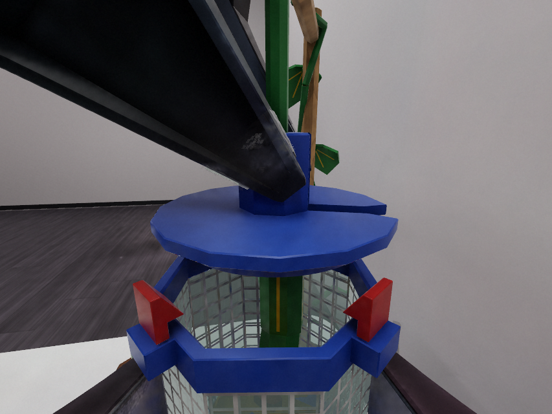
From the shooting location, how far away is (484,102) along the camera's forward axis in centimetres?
48.6

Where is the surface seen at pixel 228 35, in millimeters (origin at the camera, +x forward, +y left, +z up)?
(58, 10, 36)

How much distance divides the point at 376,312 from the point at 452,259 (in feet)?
2.047

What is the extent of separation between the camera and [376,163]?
2.821 ft

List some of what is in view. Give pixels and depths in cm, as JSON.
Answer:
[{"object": "cage lid", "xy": [207, 226], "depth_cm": 6.9}]

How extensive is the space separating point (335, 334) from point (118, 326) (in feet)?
5.171

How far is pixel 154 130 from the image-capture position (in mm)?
64

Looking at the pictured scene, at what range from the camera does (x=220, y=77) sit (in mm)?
65

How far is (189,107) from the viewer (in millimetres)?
68

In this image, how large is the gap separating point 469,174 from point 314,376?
23.51 inches

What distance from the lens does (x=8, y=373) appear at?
0.299 metres

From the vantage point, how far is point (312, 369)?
0.060 metres

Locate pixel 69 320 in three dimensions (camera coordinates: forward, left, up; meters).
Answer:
(1.372, 1.024, -0.564)

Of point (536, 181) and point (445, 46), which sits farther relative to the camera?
point (445, 46)

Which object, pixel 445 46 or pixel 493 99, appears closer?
pixel 493 99

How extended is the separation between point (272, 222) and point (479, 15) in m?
0.659

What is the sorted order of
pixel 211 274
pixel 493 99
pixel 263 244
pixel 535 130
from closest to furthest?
pixel 263 244 < pixel 211 274 < pixel 535 130 < pixel 493 99

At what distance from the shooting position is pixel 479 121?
0.497m
